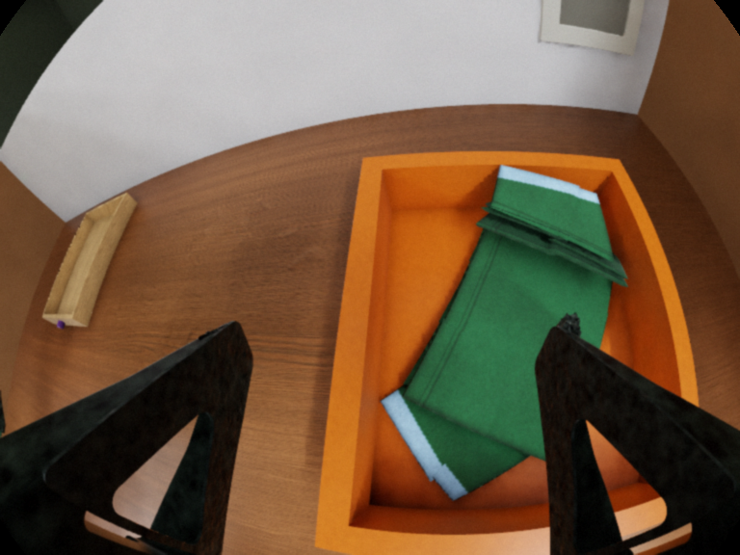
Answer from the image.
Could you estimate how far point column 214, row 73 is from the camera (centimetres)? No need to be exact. Maybe 37 cm.
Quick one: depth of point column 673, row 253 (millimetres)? About 246 mm from the camera.
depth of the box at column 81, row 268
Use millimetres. Roughly 478 mm.
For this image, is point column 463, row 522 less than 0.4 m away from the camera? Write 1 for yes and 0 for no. 1
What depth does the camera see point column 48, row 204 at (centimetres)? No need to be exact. Close to 58 cm.
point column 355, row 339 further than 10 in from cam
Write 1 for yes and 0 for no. 0
